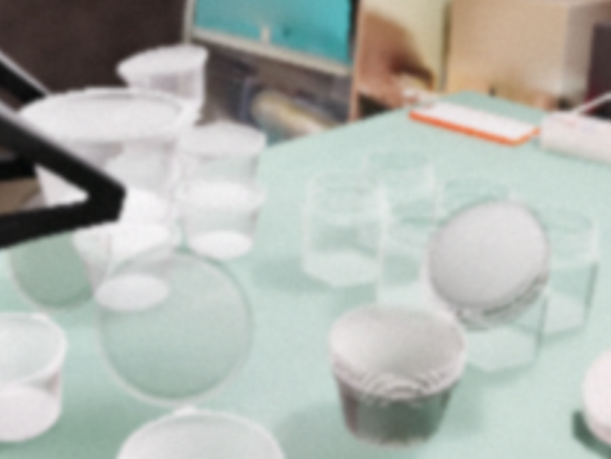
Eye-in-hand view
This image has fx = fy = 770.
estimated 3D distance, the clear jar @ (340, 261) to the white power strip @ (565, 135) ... 383 mm
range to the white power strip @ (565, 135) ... 786 mm
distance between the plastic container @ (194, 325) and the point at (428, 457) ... 137 mm
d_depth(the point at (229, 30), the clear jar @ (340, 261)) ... 744 mm
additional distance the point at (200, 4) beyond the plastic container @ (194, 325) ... 964 mm
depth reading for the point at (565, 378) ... 435 mm
